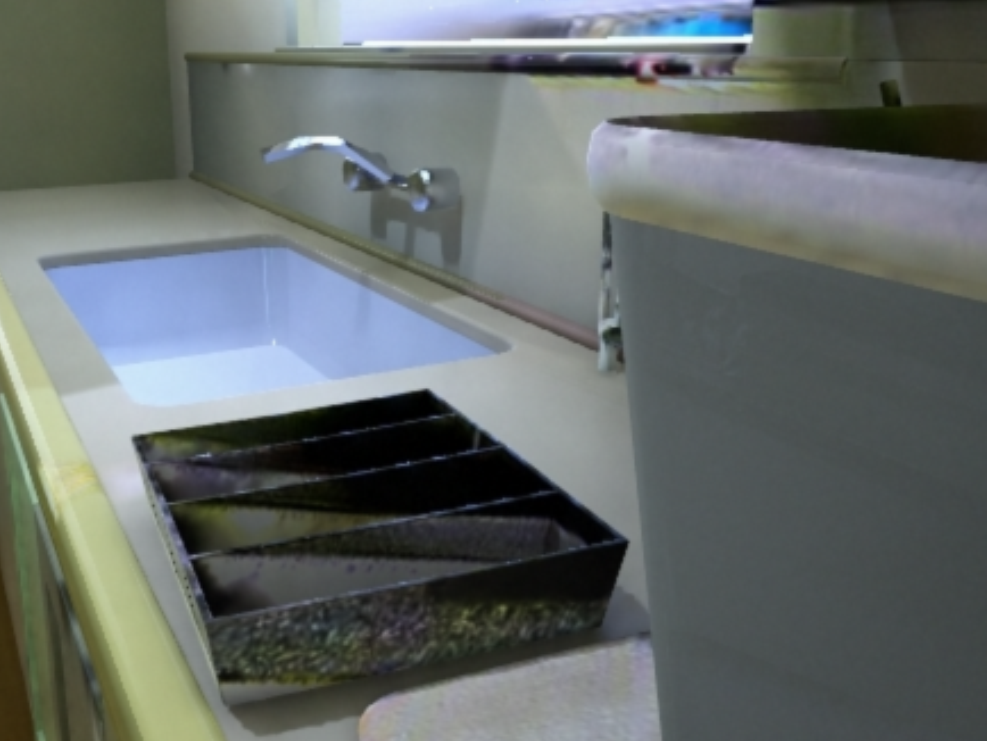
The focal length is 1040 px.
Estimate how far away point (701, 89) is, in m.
0.867
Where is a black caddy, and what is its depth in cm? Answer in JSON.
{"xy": [419, 558], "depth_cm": 56.5}
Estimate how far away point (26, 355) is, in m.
0.999
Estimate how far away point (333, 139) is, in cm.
130.8
